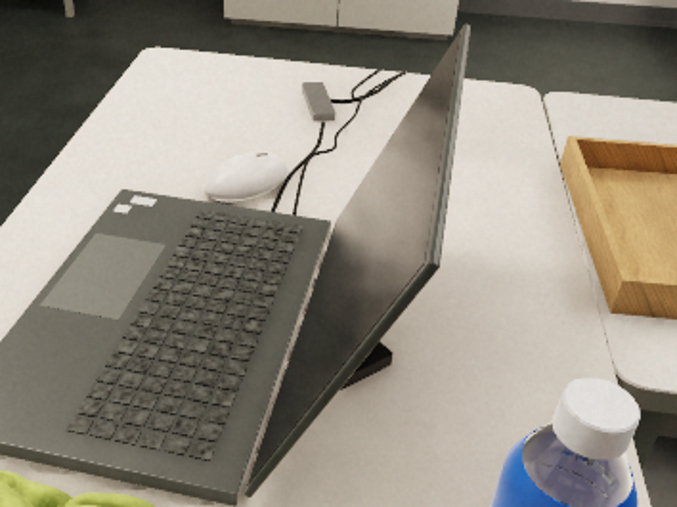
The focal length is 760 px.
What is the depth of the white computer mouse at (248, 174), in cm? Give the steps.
Actual size ≈ 9.8 cm
Opposite edges: (202, 190), (284, 163)
Size in the image = sqrt((284 - 202)^2 + (190 - 163)^2) = 86 px
Depth = focal length * actual size / size in the image = 760 * 9.8 / 86 = 86.6 cm
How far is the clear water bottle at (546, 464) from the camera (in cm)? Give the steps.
Actual size ≈ 5.6 cm
Opposite edges: (502, 463), (629, 466)
Size in the image = sqrt((629 - 502)^2 + (466 - 463)^2) = 127 px
Depth = focal length * actual size / size in the image = 760 * 5.6 / 127 = 33.5 cm
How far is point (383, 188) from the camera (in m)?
0.603
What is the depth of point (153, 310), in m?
0.663
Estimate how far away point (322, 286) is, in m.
0.647
